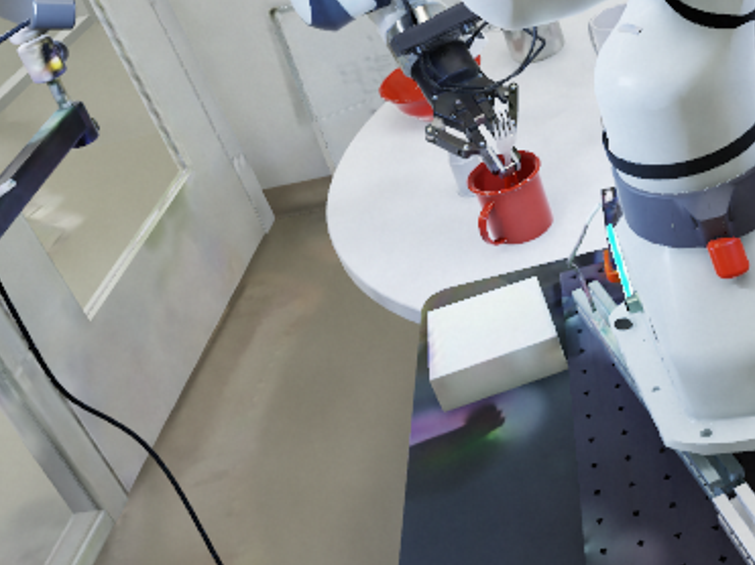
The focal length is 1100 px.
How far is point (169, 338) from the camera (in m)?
2.535
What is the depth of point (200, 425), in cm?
242.1
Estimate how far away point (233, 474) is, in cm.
224.7
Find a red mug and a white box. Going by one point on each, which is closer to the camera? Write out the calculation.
Red mug: at (519, 222), depth ≈ 128.1 cm
White box: at (473, 344), depth ≈ 91.8 cm
Comparison: 91.8 < 128.1
Closer to the camera: white box
